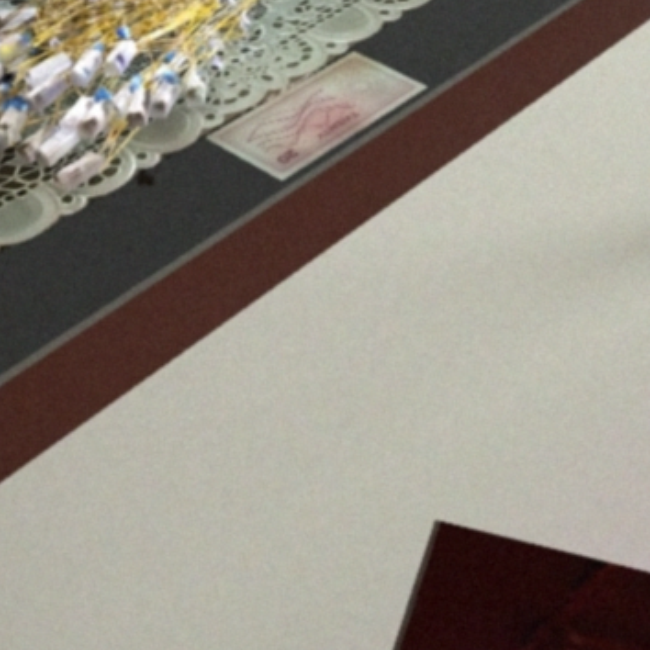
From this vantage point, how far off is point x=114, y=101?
32.2 in
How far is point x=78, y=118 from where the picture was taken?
32.1 in
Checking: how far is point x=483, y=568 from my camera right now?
30.3 in
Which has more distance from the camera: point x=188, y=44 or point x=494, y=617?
point x=188, y=44
